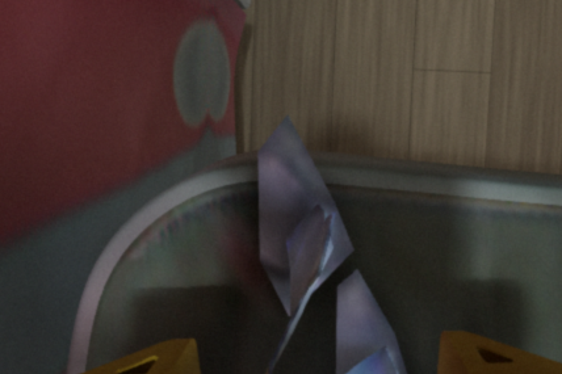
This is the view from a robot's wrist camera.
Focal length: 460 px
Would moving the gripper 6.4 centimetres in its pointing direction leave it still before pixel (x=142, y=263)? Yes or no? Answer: No.
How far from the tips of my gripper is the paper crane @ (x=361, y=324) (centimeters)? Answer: 3.6 centimetres.
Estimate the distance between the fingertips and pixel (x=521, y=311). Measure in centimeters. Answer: 6.6 centimetres.
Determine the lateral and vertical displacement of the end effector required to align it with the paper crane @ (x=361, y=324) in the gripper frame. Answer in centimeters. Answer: Right 1.1 centimetres, then down 2.1 centimetres.
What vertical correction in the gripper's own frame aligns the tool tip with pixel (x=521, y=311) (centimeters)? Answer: Down 2.0 centimetres.
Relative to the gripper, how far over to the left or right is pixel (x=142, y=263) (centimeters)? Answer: Left 4.7 centimetres.
